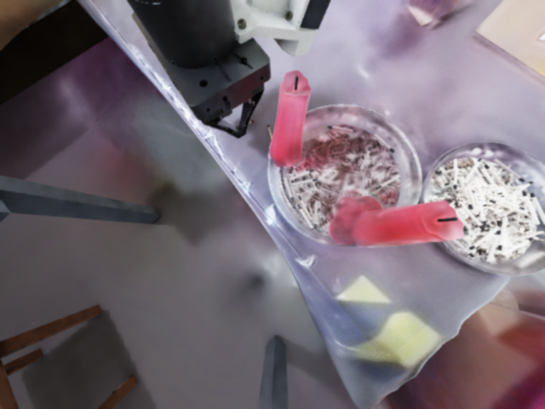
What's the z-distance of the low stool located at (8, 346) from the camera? 397 mm
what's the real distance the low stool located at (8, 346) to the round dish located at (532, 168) 990 mm
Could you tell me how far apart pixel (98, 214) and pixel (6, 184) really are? 161 mm
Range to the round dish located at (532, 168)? 192 mm
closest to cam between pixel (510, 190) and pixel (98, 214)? Pixel (510, 190)
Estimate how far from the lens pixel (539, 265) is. 171 mm
